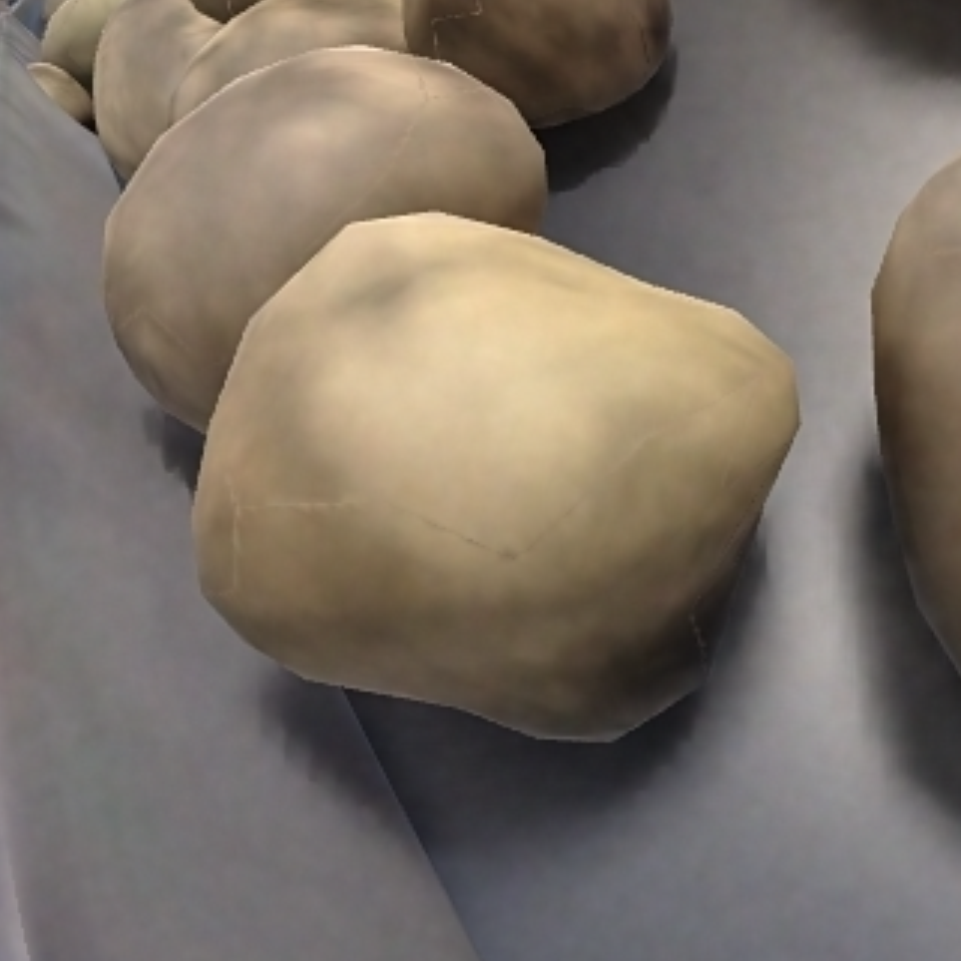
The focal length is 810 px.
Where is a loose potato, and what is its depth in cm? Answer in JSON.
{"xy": [573, 552], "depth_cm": 4.0}
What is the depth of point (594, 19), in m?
0.09
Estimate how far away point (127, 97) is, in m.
0.13
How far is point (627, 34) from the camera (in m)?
0.09
